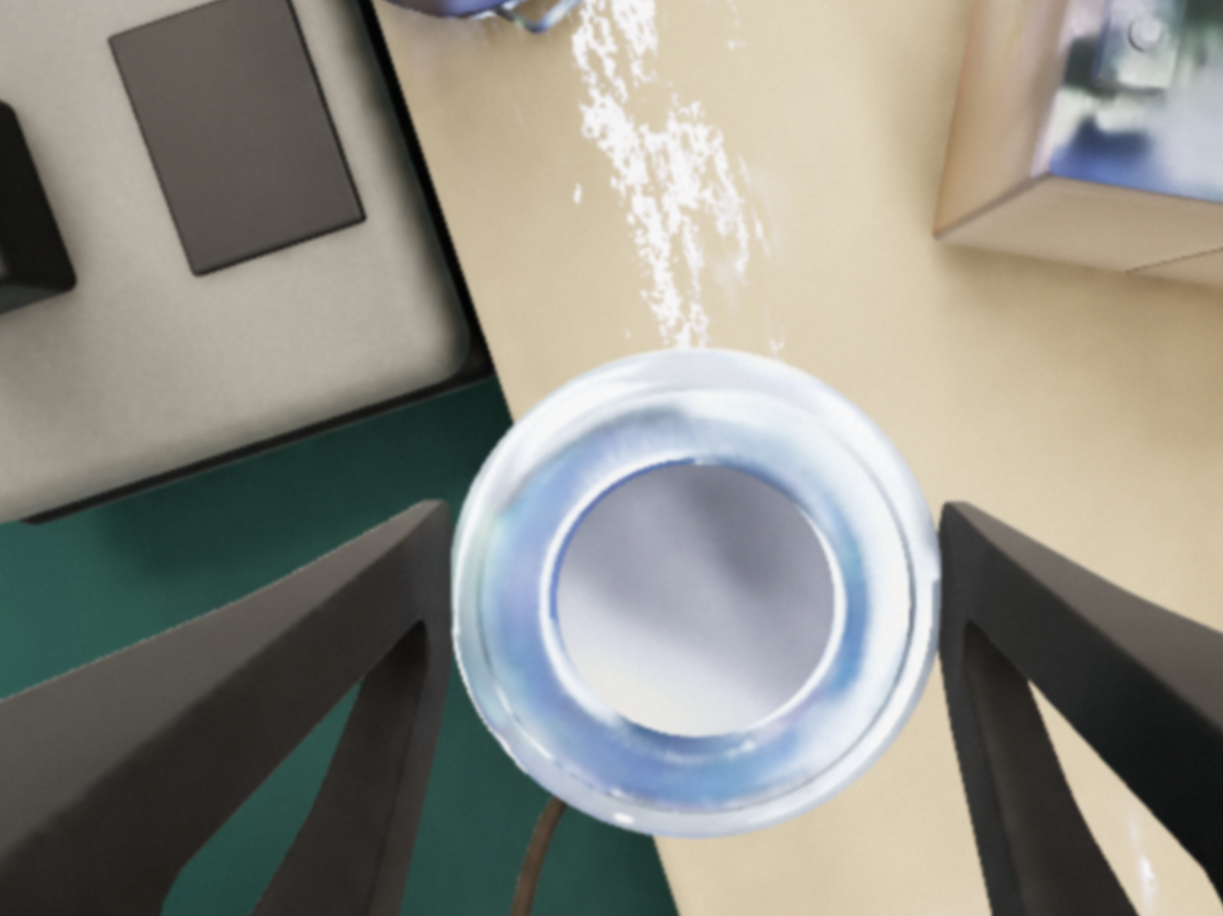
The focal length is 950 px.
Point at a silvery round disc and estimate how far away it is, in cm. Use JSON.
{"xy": [665, 553], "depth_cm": 11.1}
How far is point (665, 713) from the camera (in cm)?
11.3
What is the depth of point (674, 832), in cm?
11.4
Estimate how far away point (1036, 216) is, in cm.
19.3
